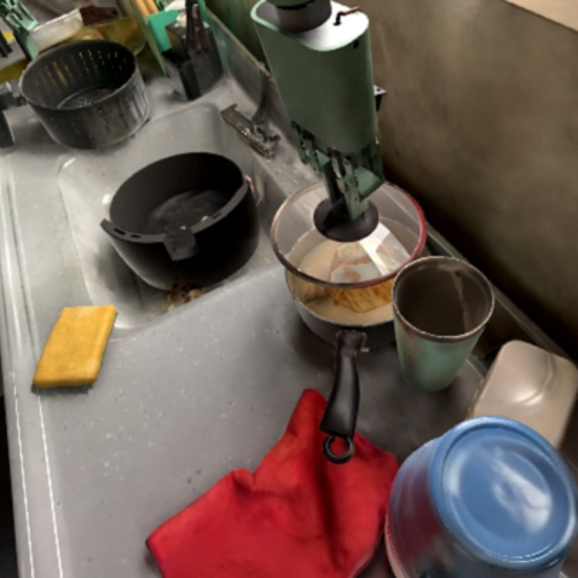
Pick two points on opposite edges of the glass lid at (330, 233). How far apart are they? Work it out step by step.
Real size ≈ 17.1 cm
Opposite edges: (270, 232), (426, 236)
Apparent size = √((426 − 270)² + (236 − 232)²) = 156 px
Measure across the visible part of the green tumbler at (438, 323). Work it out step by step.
Real size ≈ 7.8 cm
Opposite edges: (394, 323), (486, 323)
Apparent size = 486 − 394 = 92 px
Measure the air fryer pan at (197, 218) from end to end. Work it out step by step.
Real size ≈ 22.8 cm
Opposite edges: (121, 254), (251, 189)
Apparent size = √((251 − 121)² + (254 − 189)²) = 145 px
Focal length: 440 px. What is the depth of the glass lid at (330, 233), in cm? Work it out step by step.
Distance = focal length × real size / apparent size = 440 × 17.1 / 156 = 48.2 cm
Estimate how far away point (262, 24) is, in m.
0.309
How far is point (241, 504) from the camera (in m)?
0.426
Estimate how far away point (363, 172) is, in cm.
40.8
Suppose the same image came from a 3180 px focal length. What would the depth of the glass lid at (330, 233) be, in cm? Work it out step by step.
Distance = focal length × real size / apparent size = 3180 × 17.1 / 156 = 348.6 cm
